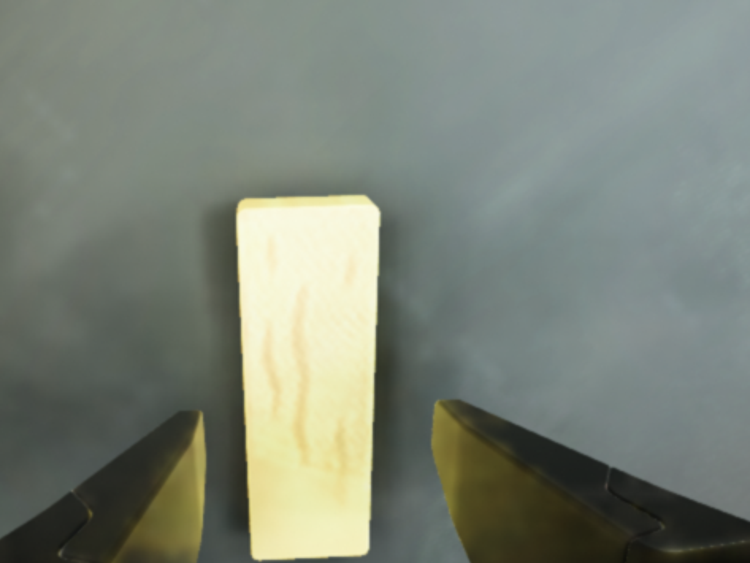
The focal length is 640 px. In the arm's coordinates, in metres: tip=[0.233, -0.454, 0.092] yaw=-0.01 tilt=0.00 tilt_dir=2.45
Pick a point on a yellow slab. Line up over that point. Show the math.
Yellow slab: pixel (305, 516)
Spot straight below the gripper: (312, 401)
Offset right in the image ≈ -0.002 m
Offset up in the image ≈ -0.027 m
Image right, in the arm's axes = (cos(yaw), sin(yaw)) = (cos(-0.01), sin(-0.01)) = (1.000, -0.010)
Image up, in the arm's axes = (-sin(yaw), cos(yaw)) = (0.010, 1.000)
Move = offset right · image right + offset up · image up = -0.002 · (1.000, -0.010) + (-0.027) · (0.010, 1.000) = (-0.002, -0.027) m
New position = tip + move = (0.233, -0.454) + (-0.002, -0.027) = (0.231, -0.481) m
Length of the move = √((-0.002)² + (-0.027)²) = 0.027 m
Lined up to begin with (within 0.02 m)? 0.027 ≥ 0.02, so no
